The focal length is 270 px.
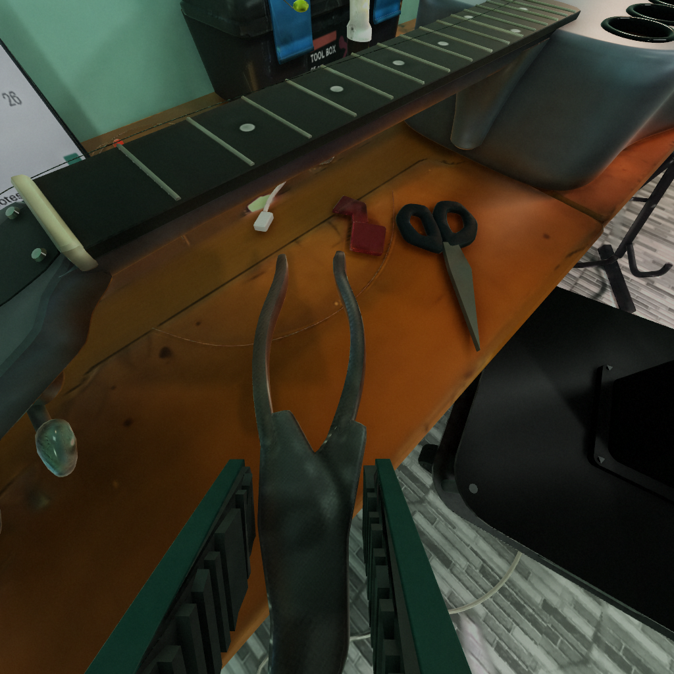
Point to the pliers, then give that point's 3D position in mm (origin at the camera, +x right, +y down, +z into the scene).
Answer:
(318, 566), at (-5, 57, 67)

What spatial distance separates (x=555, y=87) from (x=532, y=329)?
39.5 cm

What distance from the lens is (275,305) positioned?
105 millimetres

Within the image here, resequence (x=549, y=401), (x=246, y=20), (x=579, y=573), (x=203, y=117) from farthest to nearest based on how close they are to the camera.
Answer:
1. (x=549, y=401)
2. (x=579, y=573)
3. (x=246, y=20)
4. (x=203, y=117)

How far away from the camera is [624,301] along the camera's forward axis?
954mm

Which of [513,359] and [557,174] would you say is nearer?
[557,174]

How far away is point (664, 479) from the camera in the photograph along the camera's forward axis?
1.201ft

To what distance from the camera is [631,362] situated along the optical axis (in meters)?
0.470

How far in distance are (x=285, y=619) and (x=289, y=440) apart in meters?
0.039

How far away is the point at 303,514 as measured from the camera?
0.072 metres

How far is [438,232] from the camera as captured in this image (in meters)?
0.226

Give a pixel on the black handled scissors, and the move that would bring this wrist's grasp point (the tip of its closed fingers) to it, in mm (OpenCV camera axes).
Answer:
(434, 234), offset (89, -130, 149)

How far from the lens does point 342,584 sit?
0.214 feet

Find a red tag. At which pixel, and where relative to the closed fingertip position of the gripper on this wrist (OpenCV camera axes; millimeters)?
[360,233], offset (27, -132, 151)

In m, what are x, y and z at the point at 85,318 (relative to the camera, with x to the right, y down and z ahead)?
(-0.083, -0.006, 0.089)

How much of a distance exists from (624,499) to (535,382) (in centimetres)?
18.1

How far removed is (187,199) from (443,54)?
0.562 ft

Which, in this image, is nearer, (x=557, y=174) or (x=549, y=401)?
(x=557, y=174)

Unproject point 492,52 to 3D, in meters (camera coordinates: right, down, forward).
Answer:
(0.090, -0.164, 0.156)

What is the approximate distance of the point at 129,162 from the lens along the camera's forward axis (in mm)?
101

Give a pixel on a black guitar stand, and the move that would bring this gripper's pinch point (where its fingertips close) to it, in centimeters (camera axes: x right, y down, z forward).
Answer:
(623, 303), offset (102.1, -16.3, 88.0)
